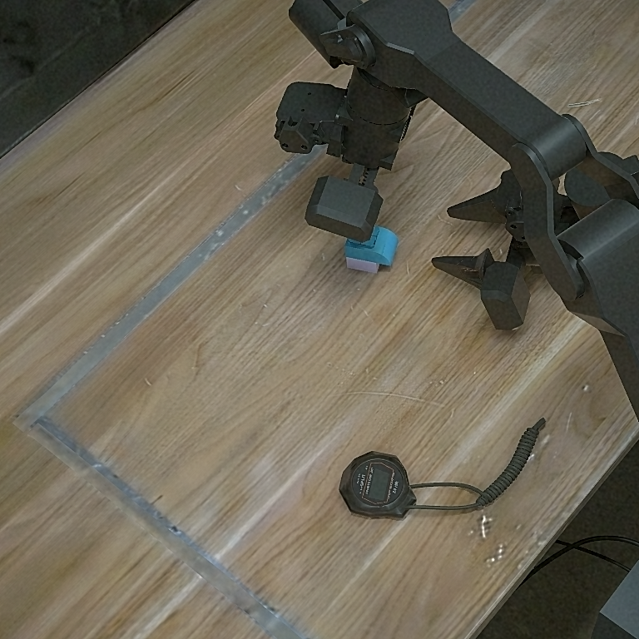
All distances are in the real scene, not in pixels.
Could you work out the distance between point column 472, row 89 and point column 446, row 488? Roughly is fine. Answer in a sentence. The distance from point column 472, row 89 to point column 446, row 488 is 40 cm.
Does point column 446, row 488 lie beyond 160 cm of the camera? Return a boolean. False
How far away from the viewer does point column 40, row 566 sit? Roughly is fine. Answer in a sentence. Point column 40, row 566 sits 117 cm from the camera.
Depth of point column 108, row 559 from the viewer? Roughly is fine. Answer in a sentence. From the viewpoint of this photo, point column 108, row 559 is 117 cm away.
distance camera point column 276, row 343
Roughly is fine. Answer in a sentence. The range from the camera to point column 276, row 343 is 128 cm.
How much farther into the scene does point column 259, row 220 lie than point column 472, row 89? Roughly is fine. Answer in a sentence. The depth of point column 259, row 220 exceeds that of point column 472, row 89 by 41 cm.
